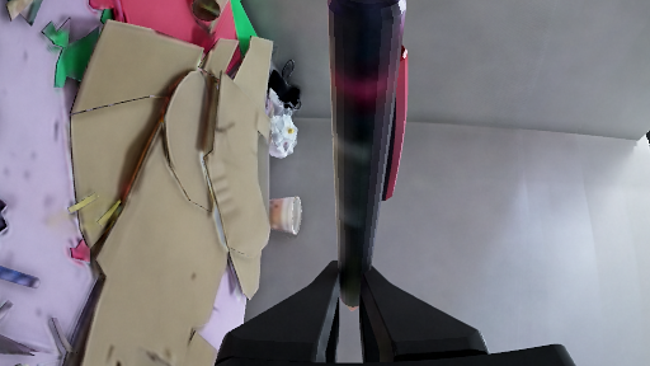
For alignment with the large cardboard sheet near (161, 229), the direction of travel is left.
Moving straight along its axis, the tool tip reaches the level of the large cardboard sheet near (161, 229) after 17.5 centimeters.
